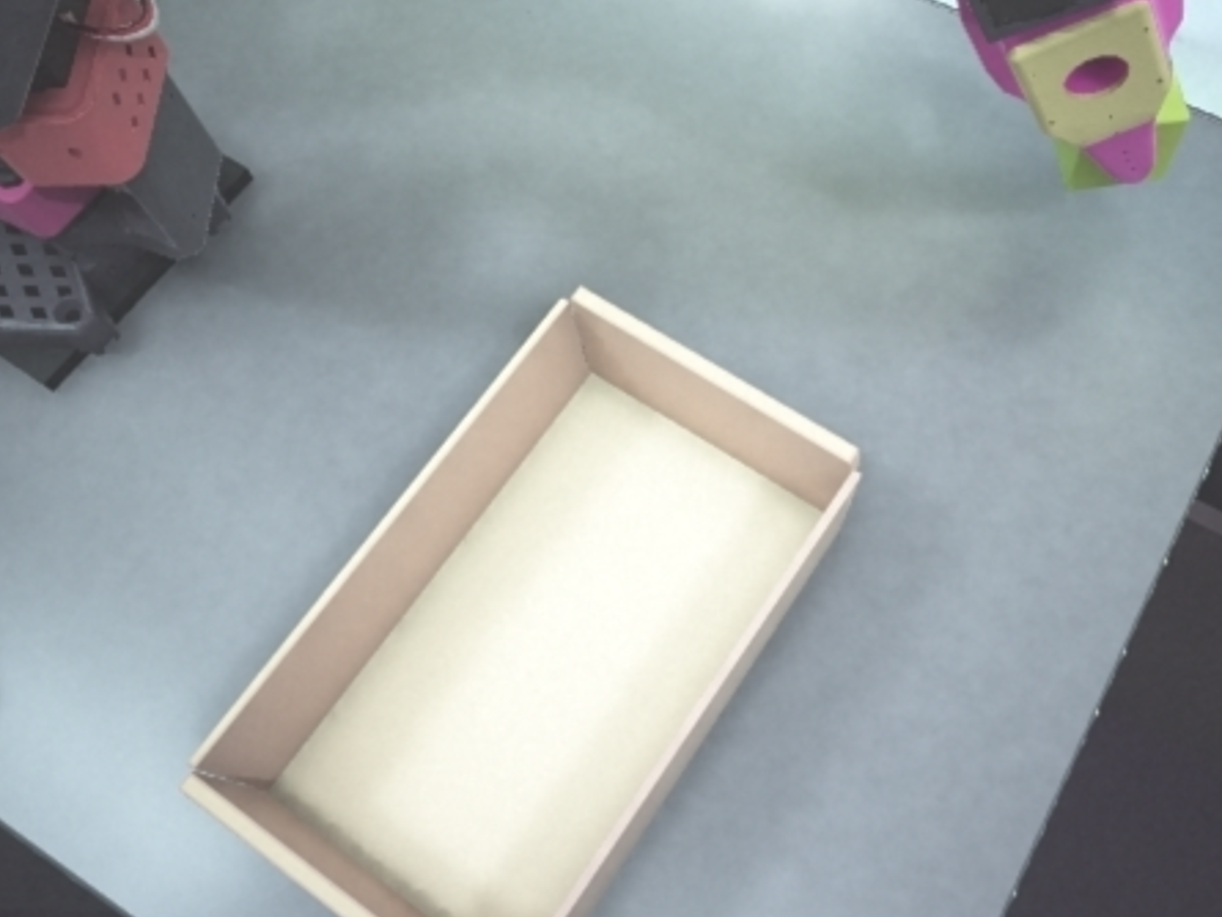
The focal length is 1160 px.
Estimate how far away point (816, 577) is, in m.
0.35
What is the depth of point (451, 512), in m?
0.34
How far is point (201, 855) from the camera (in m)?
0.33
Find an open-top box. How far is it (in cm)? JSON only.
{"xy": [547, 553], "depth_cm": 35.4}
